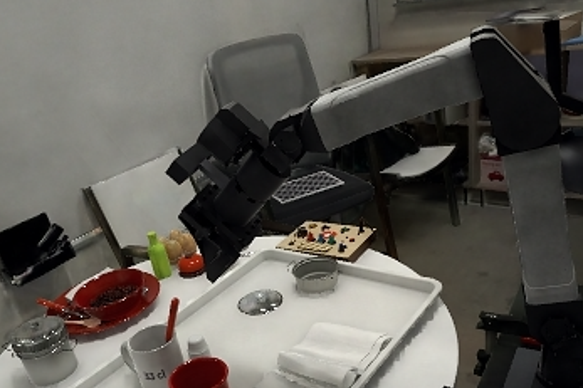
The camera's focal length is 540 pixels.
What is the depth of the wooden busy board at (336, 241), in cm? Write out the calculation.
Physical size ≈ 19.8 cm
Edges: (290, 233), (369, 247)
Apparent size = √((369 − 290)² + (247 − 233)²) = 80 px
Depth = focal length × physical size / apparent size = 540 × 19.8 / 80 = 133.7 cm
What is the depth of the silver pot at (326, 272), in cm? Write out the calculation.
Physical size ≈ 9.5 cm
Edges: (295, 279), (339, 270)
Apparent size = √((339 − 295)² + (279 − 270)²) = 45 px
Depth = focal length × physical size / apparent size = 540 × 9.5 / 45 = 114.0 cm
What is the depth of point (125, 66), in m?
2.03
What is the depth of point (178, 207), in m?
2.21
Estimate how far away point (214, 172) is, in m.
0.74
